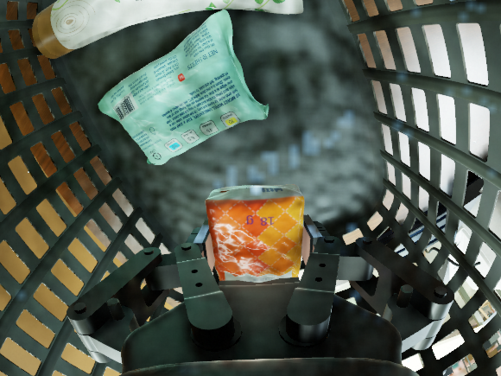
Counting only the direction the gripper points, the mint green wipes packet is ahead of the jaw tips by 0.8 in.
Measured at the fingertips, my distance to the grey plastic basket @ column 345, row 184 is 4.5 in.
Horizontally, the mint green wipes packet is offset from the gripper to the left.
